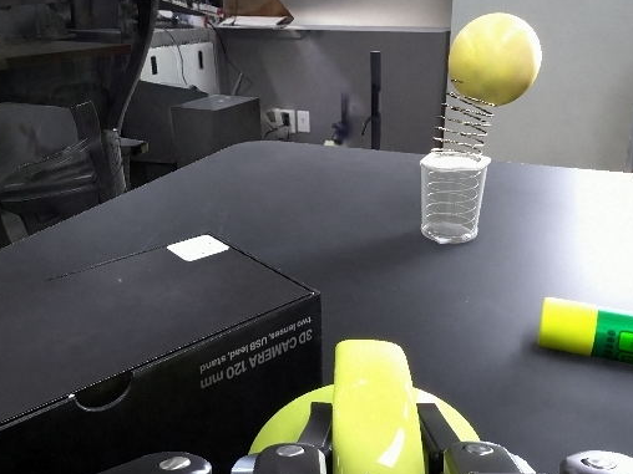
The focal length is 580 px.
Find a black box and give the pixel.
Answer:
(80, 356)

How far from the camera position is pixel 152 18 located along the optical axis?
113.4 centimetres

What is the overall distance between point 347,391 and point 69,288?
0.20 meters

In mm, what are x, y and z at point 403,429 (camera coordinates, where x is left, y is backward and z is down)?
(-17, -112, 37)

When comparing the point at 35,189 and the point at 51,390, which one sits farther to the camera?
the point at 35,189

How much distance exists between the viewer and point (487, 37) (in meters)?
0.44

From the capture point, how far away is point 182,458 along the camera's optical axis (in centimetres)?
9.6

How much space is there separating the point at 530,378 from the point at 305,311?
0.15 metres

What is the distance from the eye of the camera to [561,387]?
0.32 m

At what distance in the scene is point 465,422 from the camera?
18.6 centimetres

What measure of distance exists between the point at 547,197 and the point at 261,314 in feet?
1.49

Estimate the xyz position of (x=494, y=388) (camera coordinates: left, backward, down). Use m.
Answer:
(-0.098, -0.318, 0.084)

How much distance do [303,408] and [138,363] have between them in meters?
0.07

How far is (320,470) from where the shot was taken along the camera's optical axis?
0.09m

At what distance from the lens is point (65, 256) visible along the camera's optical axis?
0.49m

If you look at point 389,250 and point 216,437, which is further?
point 389,250

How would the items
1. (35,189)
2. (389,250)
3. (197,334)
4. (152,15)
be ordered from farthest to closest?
(152,15), (35,189), (389,250), (197,334)

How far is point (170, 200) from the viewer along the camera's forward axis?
2.021ft
